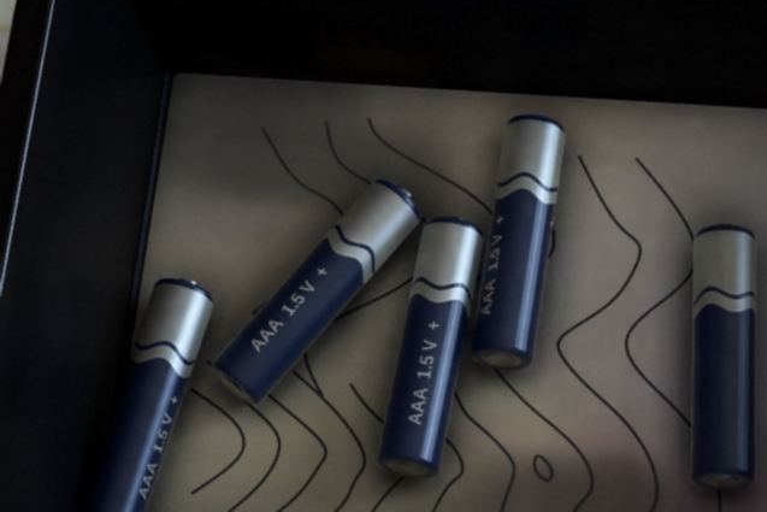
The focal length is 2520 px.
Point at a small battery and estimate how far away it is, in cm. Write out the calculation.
Pixel: (159, 331)
Edges: (119, 390), (179, 410)
Span in the image = sqrt((179 - 119)^2 + (410 - 390)^2) = 63 px
Actual span: about 1.0 cm
Distance = focal length * actual span / span in the image = 2520 * 1.0 / 63 = 40.0 cm
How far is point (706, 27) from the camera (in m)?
0.419
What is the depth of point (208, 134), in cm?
43.6
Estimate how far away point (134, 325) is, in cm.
42.2
